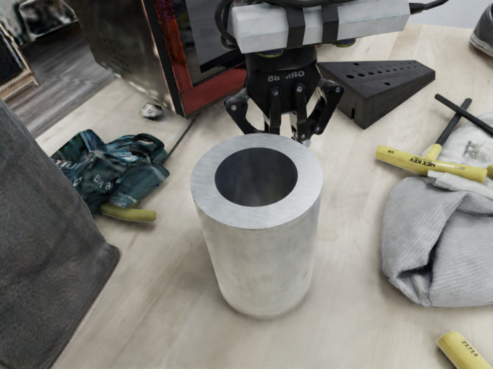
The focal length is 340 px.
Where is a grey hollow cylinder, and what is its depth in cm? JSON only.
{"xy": [240, 216], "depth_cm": 23.3}
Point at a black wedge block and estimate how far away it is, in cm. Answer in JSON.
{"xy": [362, 86], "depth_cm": 52.3}
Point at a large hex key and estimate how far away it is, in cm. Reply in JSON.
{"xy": [464, 114], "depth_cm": 49.2}
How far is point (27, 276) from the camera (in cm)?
27.9
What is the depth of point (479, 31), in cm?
63.1
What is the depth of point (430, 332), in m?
0.316
